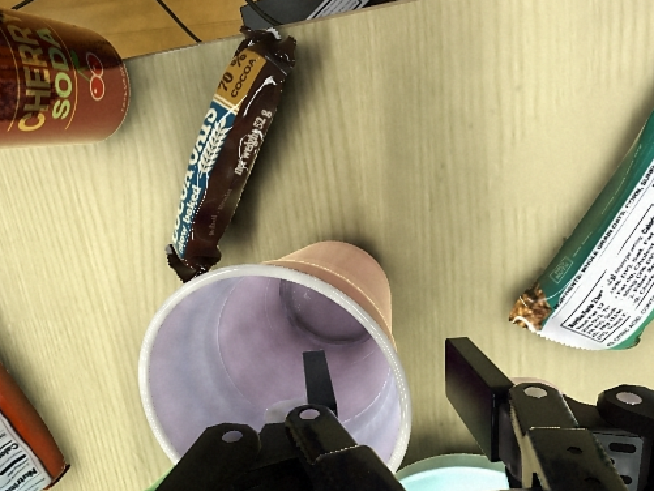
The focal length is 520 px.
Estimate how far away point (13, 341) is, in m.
0.35
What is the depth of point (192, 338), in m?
0.20
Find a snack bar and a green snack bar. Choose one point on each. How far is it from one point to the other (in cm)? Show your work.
Snack bar: at (204, 220), depth: about 25.5 cm
Green snack bar: at (602, 264), depth: about 21.6 cm
Offset in the image plane: about 17.2 cm
Depth offset = 25.5 - 21.6 = 3.9 cm
Straight-line distance = sqrt(offset in the image plane^2 + depth offset^2) = sqrt(17.2^2 + 3.9^2) = 17.6 cm
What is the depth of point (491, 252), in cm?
25.1
